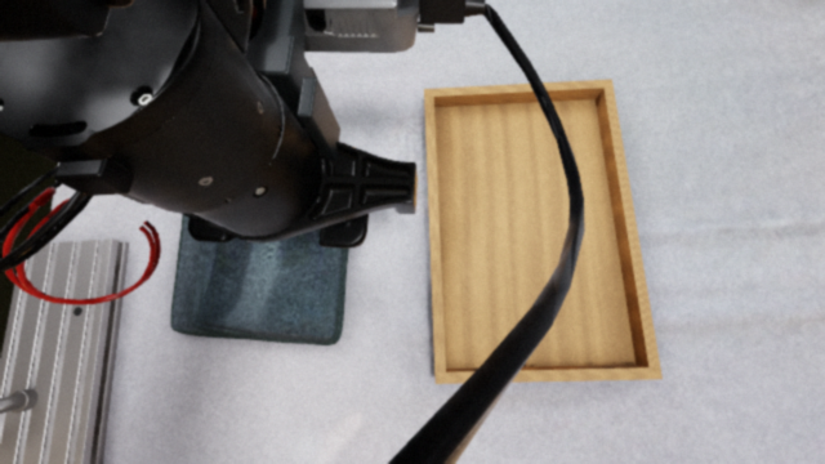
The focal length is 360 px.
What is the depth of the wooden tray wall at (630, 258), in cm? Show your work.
Real size ≈ 22.2 cm
Endpoints: (602, 90), (648, 367)
Apparent size = √((648 − 602)² + (367 − 90)²) = 281 px
Distance from the camera = focal length × real size ÷ apparent size = 360 × 22.2 ÷ 281 = 28.4 cm
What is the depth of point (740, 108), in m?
0.326
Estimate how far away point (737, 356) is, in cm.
28.2
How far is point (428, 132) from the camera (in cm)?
30.6
